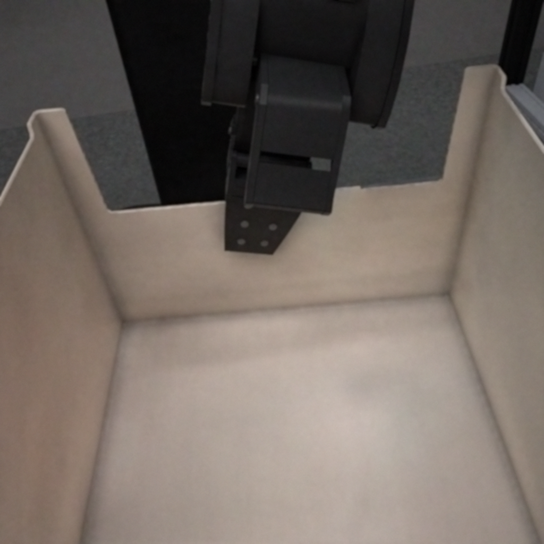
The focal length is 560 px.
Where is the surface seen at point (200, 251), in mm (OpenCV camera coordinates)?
(-40, -11, 310)

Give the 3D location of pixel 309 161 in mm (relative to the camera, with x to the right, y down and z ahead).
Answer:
(18, -52, 261)

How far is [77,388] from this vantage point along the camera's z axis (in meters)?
0.268

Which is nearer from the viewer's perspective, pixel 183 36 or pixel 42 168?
pixel 42 168

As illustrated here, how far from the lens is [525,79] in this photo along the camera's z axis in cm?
183.0

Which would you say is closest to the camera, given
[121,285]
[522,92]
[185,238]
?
[185,238]

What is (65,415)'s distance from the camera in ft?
0.826

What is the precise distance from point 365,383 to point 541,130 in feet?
5.030

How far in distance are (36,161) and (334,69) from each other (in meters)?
0.134

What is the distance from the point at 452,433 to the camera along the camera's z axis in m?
0.281

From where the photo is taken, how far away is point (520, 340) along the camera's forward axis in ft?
0.791

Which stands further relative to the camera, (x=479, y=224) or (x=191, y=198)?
(x=191, y=198)

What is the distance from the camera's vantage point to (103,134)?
70.43 inches

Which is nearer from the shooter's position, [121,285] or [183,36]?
[121,285]

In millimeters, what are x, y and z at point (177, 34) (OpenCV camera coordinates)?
(-93, -233, 549)

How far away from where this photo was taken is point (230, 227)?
0.280m

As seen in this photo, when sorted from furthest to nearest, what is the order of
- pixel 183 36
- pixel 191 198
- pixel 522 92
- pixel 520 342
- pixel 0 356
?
1. pixel 522 92
2. pixel 191 198
3. pixel 183 36
4. pixel 520 342
5. pixel 0 356

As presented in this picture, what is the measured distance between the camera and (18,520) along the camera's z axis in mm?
203

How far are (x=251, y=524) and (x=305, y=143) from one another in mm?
173

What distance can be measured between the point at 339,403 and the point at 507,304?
101 millimetres

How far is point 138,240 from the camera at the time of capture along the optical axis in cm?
30.3

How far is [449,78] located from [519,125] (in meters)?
1.828

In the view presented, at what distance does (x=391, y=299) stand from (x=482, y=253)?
3.09 inches
